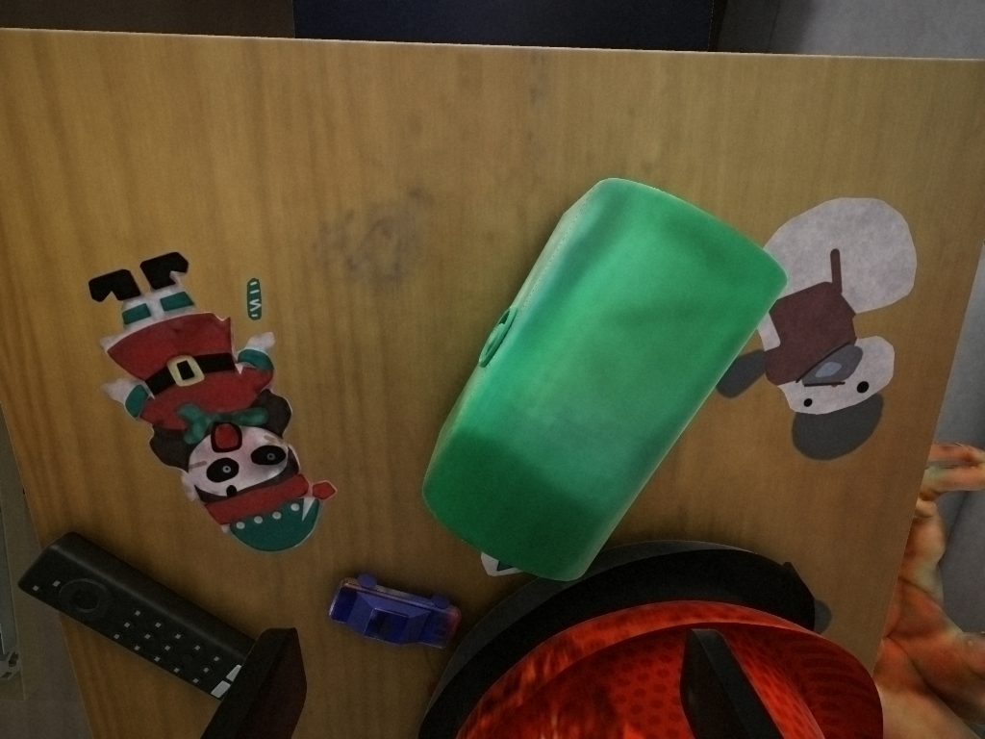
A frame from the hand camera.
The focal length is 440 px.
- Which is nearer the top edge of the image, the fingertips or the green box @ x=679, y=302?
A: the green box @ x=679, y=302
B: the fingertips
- A
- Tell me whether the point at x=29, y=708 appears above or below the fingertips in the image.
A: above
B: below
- B
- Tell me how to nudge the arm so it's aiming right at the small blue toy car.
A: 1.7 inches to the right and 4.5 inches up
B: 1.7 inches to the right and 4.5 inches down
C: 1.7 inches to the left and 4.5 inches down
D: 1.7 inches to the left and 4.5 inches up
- C
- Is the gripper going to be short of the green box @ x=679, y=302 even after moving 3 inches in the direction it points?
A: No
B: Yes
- A
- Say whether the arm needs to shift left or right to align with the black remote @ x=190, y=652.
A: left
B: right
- A
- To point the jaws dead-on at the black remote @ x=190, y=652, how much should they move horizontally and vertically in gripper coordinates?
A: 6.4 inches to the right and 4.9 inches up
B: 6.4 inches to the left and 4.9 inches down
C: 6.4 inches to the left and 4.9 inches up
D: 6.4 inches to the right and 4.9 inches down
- B
